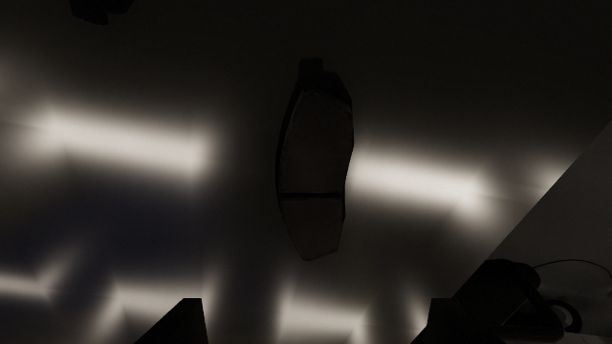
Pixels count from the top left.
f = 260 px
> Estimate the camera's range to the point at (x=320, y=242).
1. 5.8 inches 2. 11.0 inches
1
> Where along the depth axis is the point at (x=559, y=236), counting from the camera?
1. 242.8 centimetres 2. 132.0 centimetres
2
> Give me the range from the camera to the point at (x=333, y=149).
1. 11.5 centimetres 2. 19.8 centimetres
1
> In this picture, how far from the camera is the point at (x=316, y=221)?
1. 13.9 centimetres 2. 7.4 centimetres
1
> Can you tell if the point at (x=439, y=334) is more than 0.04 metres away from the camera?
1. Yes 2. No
1
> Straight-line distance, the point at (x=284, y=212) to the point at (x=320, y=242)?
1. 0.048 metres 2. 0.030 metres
2
